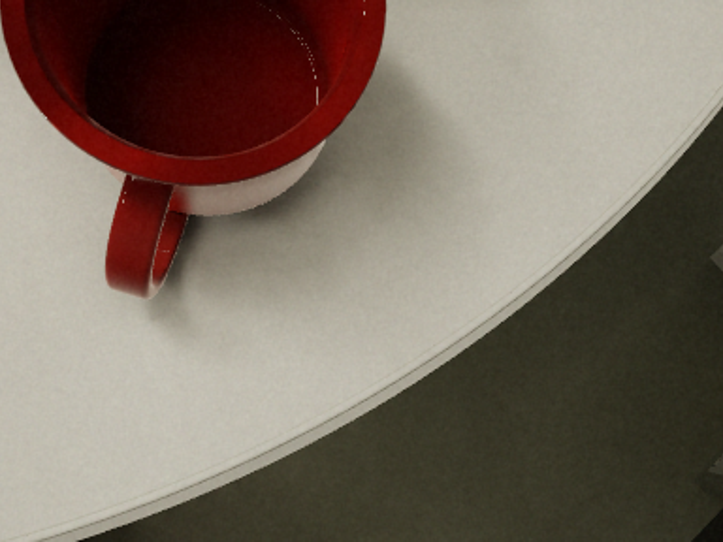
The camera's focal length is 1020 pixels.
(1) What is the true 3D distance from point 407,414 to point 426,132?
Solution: about 734 mm
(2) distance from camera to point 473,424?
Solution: about 1044 mm
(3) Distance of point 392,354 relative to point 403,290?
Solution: about 21 mm
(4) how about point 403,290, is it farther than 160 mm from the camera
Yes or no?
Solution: yes
